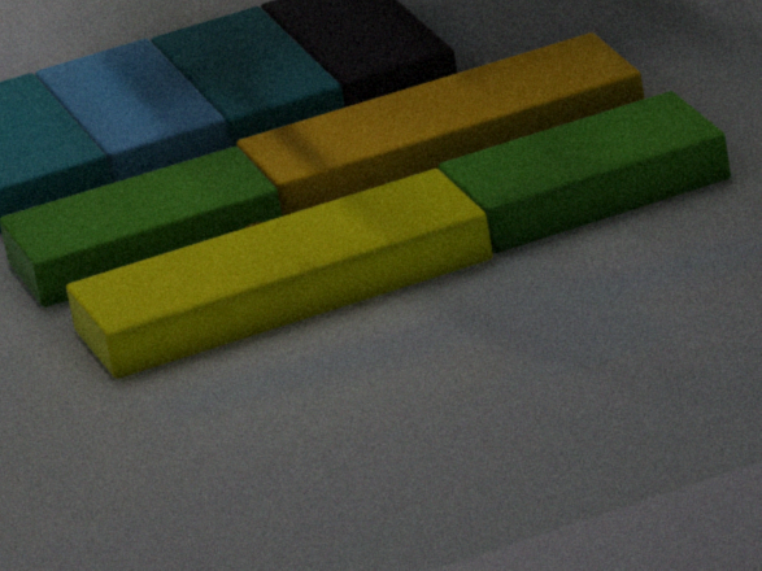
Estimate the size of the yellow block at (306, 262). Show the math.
Real size ≈ 9.9 cm
Edges: (79, 335), (478, 207)
Size in pixels = √((478 − 79)² + (335 − 207)²) = 419 px
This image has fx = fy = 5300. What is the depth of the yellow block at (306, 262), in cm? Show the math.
Distance from the camera = focal length × real size ÷ size in pixels = 5300 × 9.9 ÷ 419 = 125.2 cm
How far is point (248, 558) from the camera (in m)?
1.136
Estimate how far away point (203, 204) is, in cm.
127.4
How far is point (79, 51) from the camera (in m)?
1.406
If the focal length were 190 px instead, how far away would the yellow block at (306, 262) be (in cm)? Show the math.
Distance from the camera = focal length × real size ÷ size in pixels = 190 × 9.9 ÷ 419 = 4.5 cm
